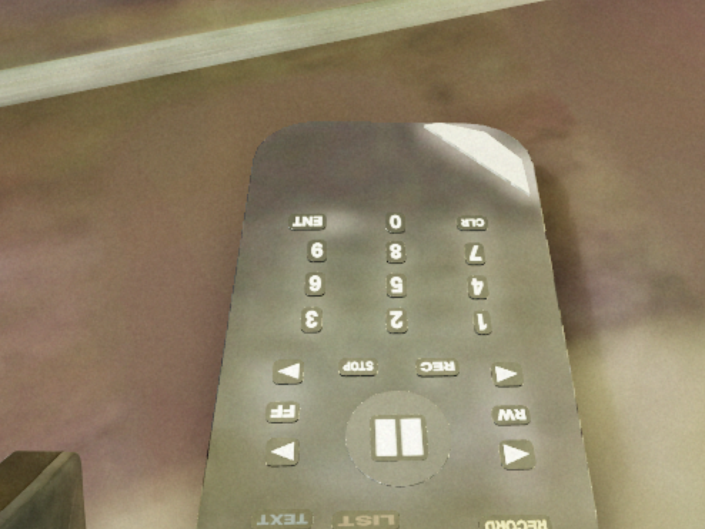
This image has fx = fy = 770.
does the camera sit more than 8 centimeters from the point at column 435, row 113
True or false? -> true
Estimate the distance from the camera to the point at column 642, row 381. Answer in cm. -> about 15.0 centimeters
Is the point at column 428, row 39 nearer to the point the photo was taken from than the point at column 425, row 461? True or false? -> false
